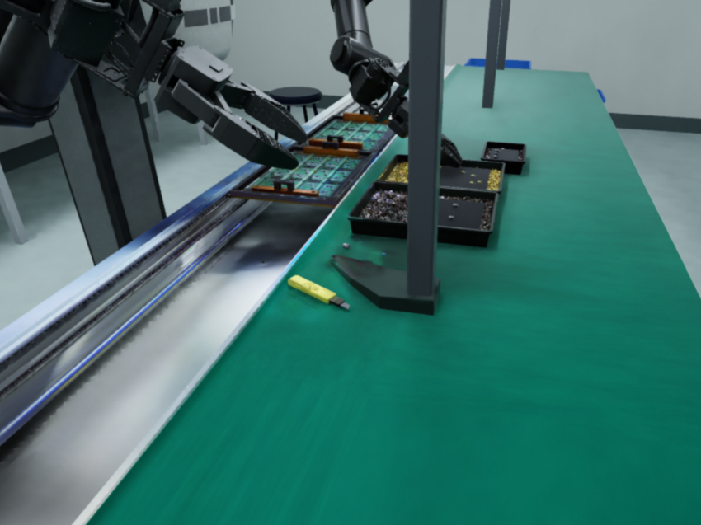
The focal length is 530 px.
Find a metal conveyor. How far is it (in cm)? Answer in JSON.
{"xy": [28, 358], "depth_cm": 66.2}
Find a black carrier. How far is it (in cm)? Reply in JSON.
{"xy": [286, 194], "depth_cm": 107.3}
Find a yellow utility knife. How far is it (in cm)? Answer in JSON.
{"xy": [292, 281], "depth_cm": 77.0}
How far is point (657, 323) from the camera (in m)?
0.711
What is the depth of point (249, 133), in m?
0.526
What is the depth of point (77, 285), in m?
0.779
